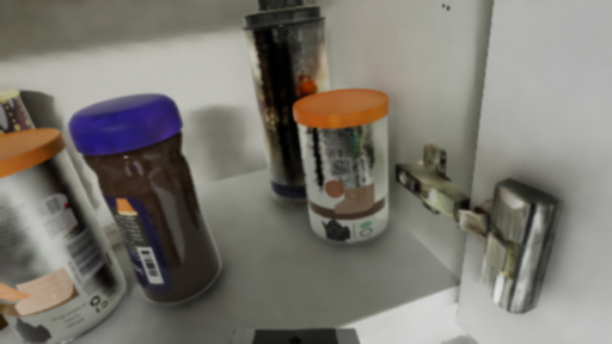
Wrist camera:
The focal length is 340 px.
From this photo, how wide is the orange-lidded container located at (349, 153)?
Approximately 6.8 cm.
